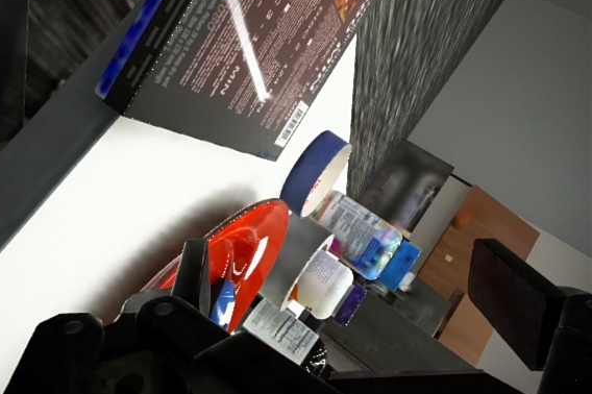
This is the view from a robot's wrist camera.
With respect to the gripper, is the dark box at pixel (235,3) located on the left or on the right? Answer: left
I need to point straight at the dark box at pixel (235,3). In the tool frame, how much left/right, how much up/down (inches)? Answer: left by 1.3in, up by 3.2in
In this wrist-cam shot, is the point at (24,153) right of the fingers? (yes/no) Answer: no
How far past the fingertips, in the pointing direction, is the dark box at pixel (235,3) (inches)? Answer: 1.1in
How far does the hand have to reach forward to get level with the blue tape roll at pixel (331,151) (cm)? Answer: 24.8cm
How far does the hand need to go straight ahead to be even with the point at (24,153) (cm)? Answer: 2.6cm
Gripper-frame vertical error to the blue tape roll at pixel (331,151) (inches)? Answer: down by 1.2in
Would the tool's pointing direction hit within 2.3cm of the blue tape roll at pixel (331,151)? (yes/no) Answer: no
